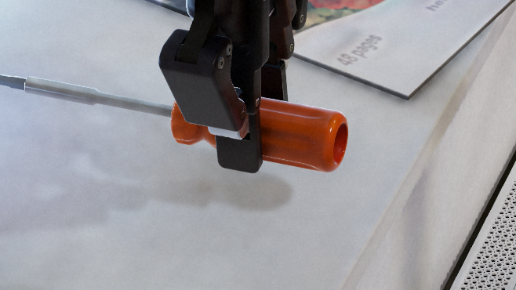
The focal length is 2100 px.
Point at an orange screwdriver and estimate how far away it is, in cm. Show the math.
Position in the image: (303, 131)
Edge pixels: (295, 166), (307, 105)
Size in pixels = sqrt((307 - 295)^2 + (166 - 105)^2) = 62 px
Real size ≈ 3.1 cm
Distance from the camera = focal length * real size / size in pixels = 2100 * 3.1 / 62 = 105.0 cm
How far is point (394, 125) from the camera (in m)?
1.093
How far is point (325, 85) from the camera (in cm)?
112.4
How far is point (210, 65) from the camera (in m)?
0.927
